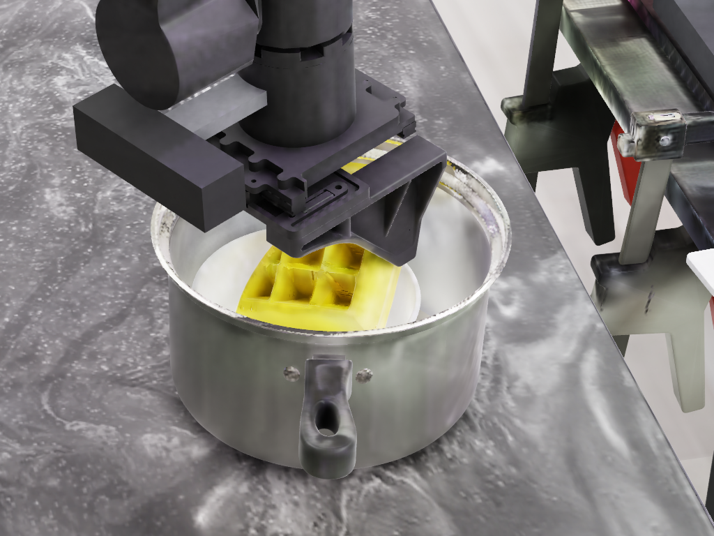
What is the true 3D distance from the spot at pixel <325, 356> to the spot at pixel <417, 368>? 0.06 m.
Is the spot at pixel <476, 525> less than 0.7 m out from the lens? No.
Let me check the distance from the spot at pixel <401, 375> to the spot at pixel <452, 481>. 0.07 m.
